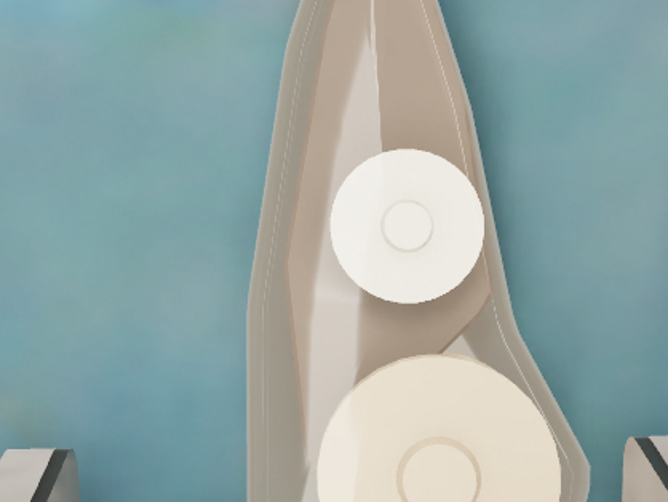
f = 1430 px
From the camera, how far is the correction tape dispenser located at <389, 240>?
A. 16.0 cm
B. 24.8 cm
A
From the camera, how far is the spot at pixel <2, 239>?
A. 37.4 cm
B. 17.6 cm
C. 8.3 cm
B
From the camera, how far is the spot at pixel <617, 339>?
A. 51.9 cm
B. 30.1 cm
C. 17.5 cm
C
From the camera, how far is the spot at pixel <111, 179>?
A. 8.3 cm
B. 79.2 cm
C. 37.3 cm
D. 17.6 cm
D
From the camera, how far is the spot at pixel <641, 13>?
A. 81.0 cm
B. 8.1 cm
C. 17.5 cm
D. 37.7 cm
C
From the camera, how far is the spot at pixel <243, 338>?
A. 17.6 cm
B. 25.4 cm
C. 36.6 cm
A
